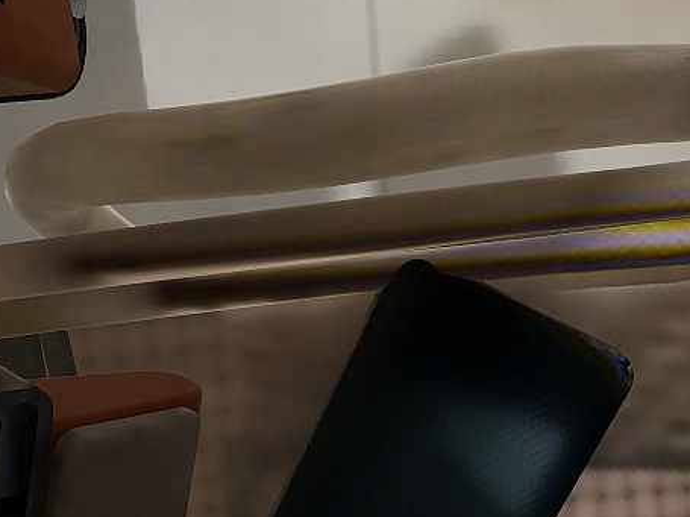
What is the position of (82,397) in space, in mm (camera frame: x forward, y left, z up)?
(93, 40, -21)

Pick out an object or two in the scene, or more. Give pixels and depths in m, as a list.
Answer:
- black phone (498, 451): 0.147 m

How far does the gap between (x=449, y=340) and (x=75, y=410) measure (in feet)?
0.275

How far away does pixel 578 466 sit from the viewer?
0.147 meters

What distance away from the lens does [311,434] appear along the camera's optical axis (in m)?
0.149

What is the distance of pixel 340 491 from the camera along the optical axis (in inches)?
5.85

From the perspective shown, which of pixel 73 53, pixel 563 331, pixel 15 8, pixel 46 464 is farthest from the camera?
pixel 73 53

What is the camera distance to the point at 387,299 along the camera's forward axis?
14.1cm

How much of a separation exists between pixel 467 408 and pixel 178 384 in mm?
71

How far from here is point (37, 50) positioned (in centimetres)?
22.4

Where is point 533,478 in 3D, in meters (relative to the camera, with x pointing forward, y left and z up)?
(0.148, -0.046, -0.054)

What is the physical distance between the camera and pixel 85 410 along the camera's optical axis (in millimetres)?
88

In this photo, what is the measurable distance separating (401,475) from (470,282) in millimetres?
50

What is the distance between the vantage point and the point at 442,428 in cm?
14.6

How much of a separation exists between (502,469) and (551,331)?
0.119 ft

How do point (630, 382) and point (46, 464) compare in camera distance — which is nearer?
point (46, 464)

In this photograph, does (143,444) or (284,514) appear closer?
(143,444)

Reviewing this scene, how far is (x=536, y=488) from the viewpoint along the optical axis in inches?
5.84
